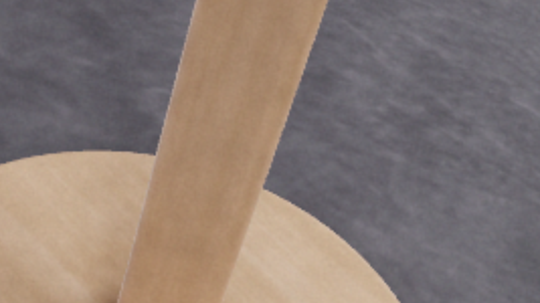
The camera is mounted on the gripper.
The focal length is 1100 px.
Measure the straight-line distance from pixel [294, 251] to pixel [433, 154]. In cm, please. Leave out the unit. 10.5
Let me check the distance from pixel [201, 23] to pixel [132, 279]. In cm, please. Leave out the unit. 7.1
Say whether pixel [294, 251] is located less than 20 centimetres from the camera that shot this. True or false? False
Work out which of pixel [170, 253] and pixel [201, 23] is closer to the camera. pixel [201, 23]
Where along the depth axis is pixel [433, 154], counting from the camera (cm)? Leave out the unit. 40.5
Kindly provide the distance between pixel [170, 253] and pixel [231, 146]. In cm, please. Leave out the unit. 3.3
